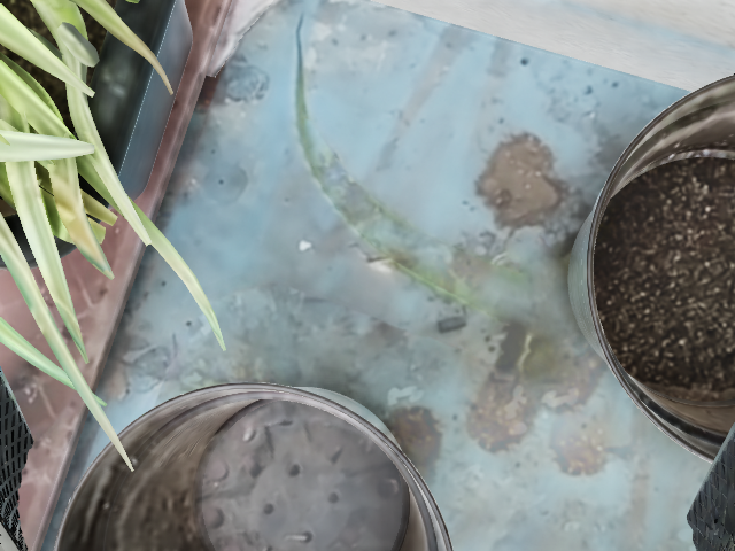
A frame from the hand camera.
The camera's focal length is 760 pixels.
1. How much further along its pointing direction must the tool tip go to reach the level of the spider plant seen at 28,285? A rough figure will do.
9 centimeters from the fingertips.
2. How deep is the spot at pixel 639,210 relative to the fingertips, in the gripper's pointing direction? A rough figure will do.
Still 20 centimeters.
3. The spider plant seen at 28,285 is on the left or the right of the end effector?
I'd say left.
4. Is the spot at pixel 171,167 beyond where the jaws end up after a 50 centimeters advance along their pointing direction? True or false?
false
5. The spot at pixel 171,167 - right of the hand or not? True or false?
false
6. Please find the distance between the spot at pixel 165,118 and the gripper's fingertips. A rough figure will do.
It's 31 centimeters.
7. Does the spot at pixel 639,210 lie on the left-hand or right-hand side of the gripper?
From what I can see, right.
